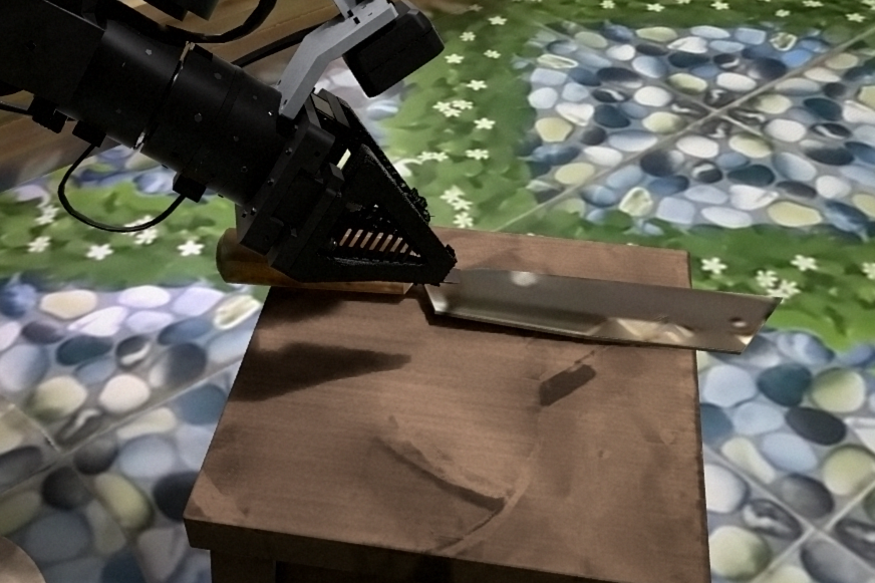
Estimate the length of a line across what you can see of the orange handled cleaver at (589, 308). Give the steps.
Real span: about 18.7 cm
Endpoints: (425, 292), (761, 326)
Span in the image = sqrt((761 - 425)^2 + (326 - 292)^2) = 338 px
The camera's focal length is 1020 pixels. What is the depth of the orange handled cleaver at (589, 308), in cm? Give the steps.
Depth = focal length * real span / span in the image = 1020 * 18.7 / 338 = 56.4 cm
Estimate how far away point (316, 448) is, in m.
0.51
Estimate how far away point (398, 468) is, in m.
0.50
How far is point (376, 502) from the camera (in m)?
0.48
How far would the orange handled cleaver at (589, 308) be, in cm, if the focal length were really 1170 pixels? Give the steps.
Depth = focal length * real span / span in the image = 1170 * 18.7 / 338 = 64.7 cm
